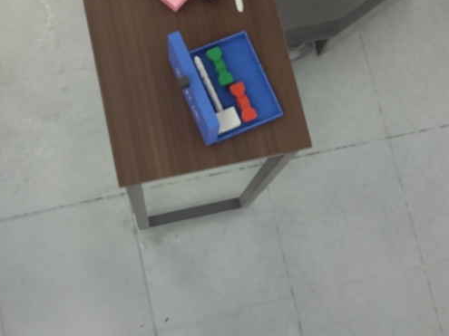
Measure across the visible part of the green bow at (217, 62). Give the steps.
Actual size ≈ 7.0 cm
Edge pixels: (211, 48), (227, 85)
Size in the image = √((227 − 211)² + (85 − 48)²) = 40 px
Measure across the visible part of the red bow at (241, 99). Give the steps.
Actual size ≈ 6.9 cm
Edge pixels: (234, 84), (251, 120)
Size in the image = √((251 − 234)² + (120 − 84)²) = 40 px
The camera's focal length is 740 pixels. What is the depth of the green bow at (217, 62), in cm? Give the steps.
Depth = focal length × actual size ÷ size in the image = 740 × 7.0 ÷ 40 = 129.5 cm
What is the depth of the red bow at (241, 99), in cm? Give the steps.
Depth = focal length × actual size ÷ size in the image = 740 × 6.9 ÷ 40 = 127.7 cm
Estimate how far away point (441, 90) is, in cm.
232.0
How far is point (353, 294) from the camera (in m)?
2.139
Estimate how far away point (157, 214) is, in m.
2.133
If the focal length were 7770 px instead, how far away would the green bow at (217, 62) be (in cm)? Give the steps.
Depth = focal length × actual size ÷ size in the image = 7770 × 7.0 ÷ 40 = 1359.8 cm
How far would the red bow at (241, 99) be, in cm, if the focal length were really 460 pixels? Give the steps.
Depth = focal length × actual size ÷ size in the image = 460 × 6.9 ÷ 40 = 79.3 cm
